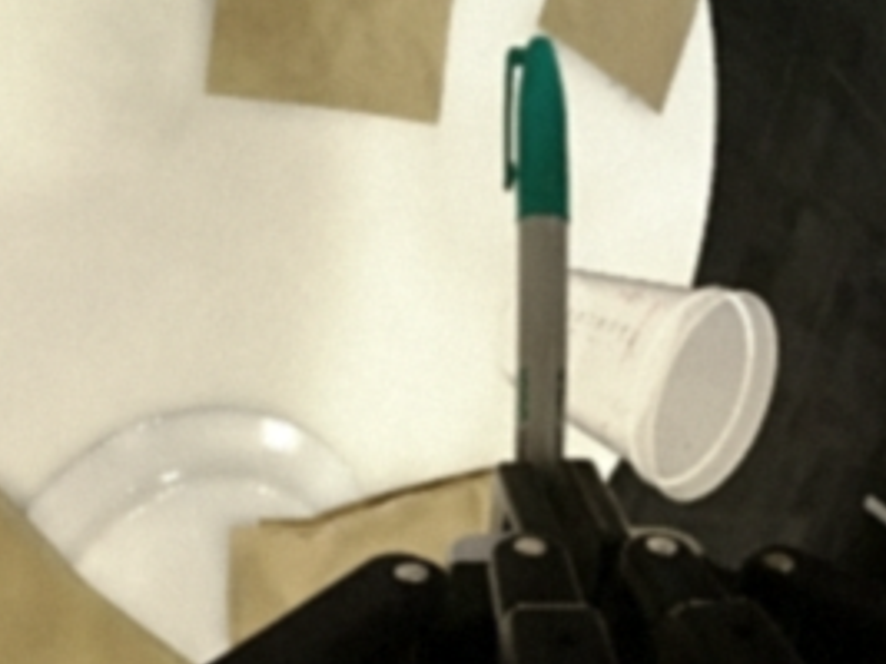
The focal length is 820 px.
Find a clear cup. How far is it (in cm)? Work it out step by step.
Pixel: (715, 346)
Edges: (651, 484), (675, 286)
Size in the image = √((675 − 651)² + (484 − 286)²) = 199 px
Actual size ≈ 8.5 cm
Depth = focal length × actual size / size in the image = 820 × 8.5 / 199 = 35.0 cm
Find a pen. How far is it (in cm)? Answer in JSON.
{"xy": [532, 230], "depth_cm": 17.3}
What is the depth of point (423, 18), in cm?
30.8
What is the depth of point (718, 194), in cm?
158.8
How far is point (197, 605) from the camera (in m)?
0.34
